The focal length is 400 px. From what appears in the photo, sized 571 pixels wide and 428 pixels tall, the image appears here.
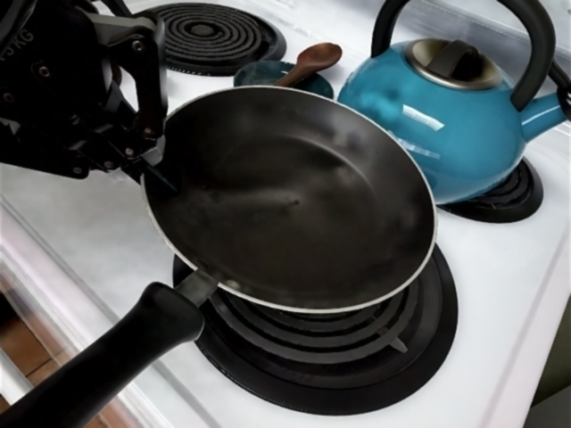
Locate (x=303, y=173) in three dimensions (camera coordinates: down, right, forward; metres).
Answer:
(-0.033, 0.015, 0.324)

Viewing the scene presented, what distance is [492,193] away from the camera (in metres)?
0.44

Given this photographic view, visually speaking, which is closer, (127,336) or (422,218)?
(127,336)

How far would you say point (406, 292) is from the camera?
1.218 feet

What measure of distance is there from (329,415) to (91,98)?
24.1 cm

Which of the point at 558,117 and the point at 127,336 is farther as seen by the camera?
the point at 558,117

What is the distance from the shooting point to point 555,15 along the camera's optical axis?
45.4 cm

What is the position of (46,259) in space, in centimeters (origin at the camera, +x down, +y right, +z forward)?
(3.5, -18.7, 31.3)

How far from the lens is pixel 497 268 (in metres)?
0.38

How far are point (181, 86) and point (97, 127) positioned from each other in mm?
334

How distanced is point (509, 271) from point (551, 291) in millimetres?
37

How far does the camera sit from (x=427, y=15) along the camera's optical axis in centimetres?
58.6

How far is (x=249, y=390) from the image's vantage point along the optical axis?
27.1cm

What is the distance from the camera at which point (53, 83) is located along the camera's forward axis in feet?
0.62

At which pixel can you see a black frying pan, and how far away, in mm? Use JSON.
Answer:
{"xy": [355, 202], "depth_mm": 316}

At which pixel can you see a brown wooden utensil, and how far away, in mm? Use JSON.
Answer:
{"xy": [305, 61], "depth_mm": 554}

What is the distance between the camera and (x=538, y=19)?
12.63 inches

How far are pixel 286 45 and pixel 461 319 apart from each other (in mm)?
492

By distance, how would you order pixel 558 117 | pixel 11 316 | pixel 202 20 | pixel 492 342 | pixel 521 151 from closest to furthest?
pixel 492 342 < pixel 558 117 < pixel 521 151 < pixel 202 20 < pixel 11 316
